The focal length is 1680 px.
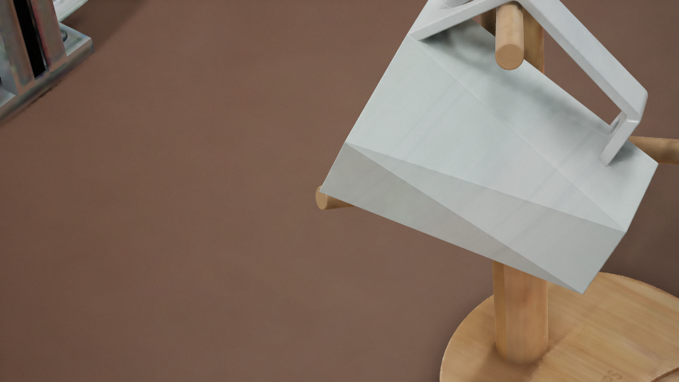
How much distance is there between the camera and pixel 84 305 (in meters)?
0.86

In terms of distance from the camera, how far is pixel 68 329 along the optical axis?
846mm

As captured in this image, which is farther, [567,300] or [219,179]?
[219,179]

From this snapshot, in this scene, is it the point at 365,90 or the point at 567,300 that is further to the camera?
the point at 365,90

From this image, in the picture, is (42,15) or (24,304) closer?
(24,304)

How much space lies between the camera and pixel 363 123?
604 millimetres

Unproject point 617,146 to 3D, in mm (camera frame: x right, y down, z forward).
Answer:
(101, -16, 610)

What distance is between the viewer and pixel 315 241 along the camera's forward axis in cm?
87.4

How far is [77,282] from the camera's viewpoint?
2.846ft

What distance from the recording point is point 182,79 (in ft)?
3.19

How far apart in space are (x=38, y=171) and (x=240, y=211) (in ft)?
0.40

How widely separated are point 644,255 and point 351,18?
25.2 centimetres

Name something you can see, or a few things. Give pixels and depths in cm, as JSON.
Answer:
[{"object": "white cup", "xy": [454, 176], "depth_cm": 60.5}]

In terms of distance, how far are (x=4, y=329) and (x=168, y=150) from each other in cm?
14.6

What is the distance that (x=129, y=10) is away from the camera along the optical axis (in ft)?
3.35

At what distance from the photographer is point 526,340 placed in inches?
30.50

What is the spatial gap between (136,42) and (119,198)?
0.428ft

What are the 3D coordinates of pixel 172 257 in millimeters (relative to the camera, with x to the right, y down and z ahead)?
(-87, 35, 874)
